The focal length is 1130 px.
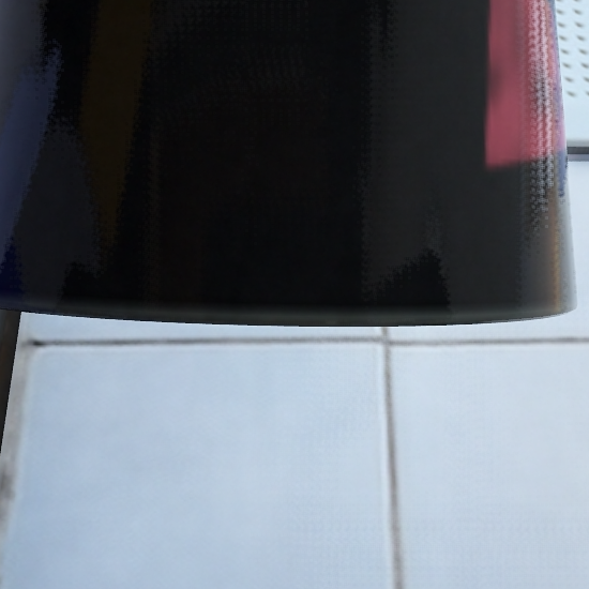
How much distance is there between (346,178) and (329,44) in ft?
0.05

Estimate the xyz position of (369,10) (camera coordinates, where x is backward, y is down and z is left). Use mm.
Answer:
(-116, -29, -8)

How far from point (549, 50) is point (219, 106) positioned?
0.04 meters

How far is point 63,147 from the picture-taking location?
11.8 centimetres

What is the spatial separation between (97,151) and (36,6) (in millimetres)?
19

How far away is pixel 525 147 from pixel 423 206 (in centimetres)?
1.8

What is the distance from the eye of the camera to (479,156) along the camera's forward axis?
122 millimetres

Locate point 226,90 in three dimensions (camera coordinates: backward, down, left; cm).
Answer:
(-11.3, -2.1, 0.7)

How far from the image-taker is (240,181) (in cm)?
11.3

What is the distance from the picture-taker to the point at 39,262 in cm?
11.9

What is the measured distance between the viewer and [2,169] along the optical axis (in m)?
0.12

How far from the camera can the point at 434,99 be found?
0.12 metres

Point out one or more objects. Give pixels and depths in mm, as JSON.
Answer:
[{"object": "black cup", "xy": [383, 134], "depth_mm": 116}]

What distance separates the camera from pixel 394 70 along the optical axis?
0.12 m

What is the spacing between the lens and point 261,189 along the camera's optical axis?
11.3 cm
